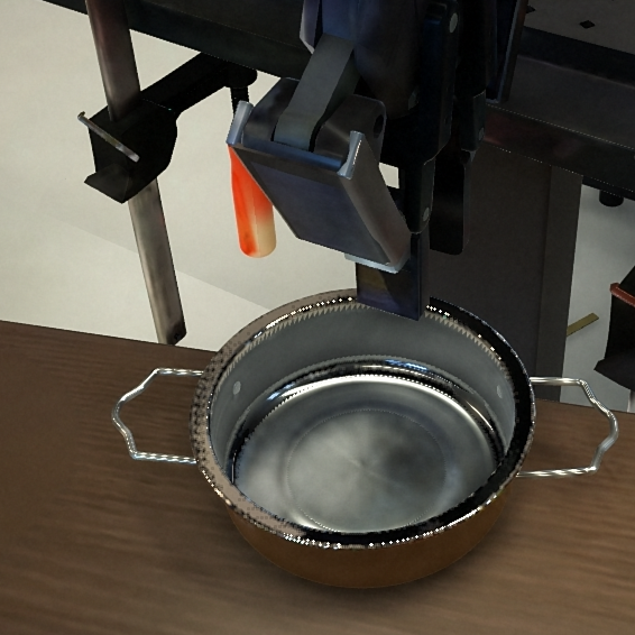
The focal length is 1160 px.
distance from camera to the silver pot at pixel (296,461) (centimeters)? around 35.9cm
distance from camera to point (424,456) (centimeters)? around 35.6cm
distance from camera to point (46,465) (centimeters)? around 36.8cm
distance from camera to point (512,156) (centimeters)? around 54.4cm
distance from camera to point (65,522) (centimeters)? around 35.1cm
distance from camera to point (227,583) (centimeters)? around 33.0cm
